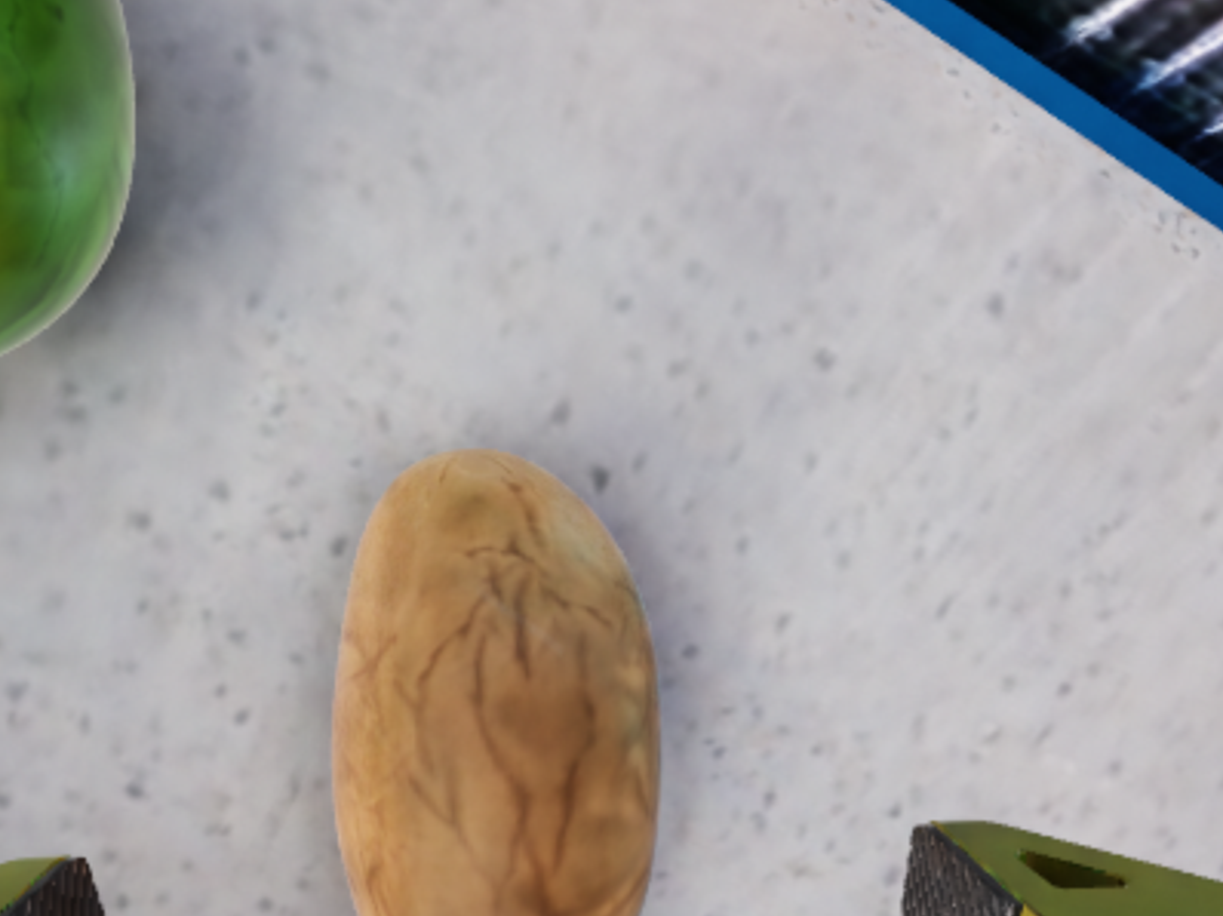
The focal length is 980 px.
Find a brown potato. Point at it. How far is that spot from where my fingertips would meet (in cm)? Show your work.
Where the fingertips would meet: at (495, 885), depth: about 9.2 cm
Brown potato: at (505, 726), depth: about 13.5 cm
Forward = object depth - fingertip depth = 13.5 - 9.2 = 4.3 cm
Right of the fingertips: about 0.1 cm
Down from the fingertips: about -0.4 cm
Total distance = sqrt(forward^2 + right^2 + down^2) = sqrt(4.3^2 + 0.1^2 + (-0.4)^2) = 4.3 cm
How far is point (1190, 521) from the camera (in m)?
0.207
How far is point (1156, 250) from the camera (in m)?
0.210
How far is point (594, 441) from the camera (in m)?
0.190
